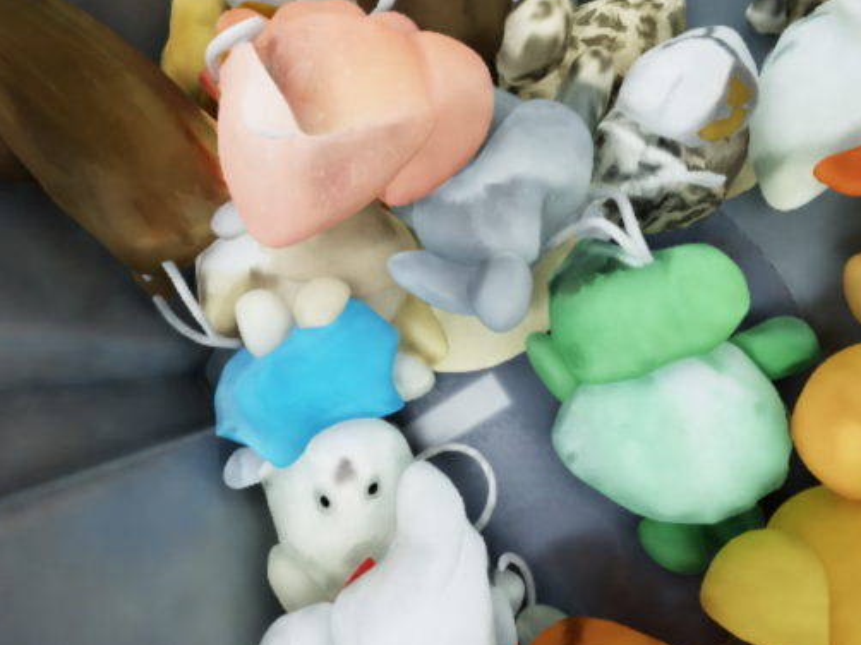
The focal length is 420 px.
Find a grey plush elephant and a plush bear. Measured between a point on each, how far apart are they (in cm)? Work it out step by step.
Grey plush elephant: pixel (489, 208), depth ~ 8.0 cm
Plush bear: pixel (289, 409), depth ~ 8.6 cm
Gap across the image ~ 5.6 cm
Depth gap = 8.6 - 8.0 = 0.6 cm
Straight-line distance = sqrt(gap across the image**2 + depth gap**2) = sqrt(5.6**2 + 0.6**2) = 5.6 cm
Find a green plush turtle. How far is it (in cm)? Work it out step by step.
Location: (690, 424)
Edge pixels: (576, 474), (745, 280)
Span in the image = sqrt((745 - 576)**2 + (474 - 280)**2) = 257 px
Physical span ~ 5.2 cm
Distance = focal length * physical span / span in the image = 420 * 5.2 / 257 = 8.5 cm
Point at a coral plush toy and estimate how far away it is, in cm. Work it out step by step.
Location: (323, 81)
Edge pixels: (217, 139), (488, 69)
Span in the image = sqrt((488 - 217)**2 + (139 - 69)**2) = 280 px
Physical span ~ 4.3 cm
Distance = focal length * physical span / span in the image = 420 * 4.3 / 280 = 6.5 cm
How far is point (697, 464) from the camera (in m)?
0.08
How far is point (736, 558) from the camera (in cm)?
7.0
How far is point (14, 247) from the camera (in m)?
0.09
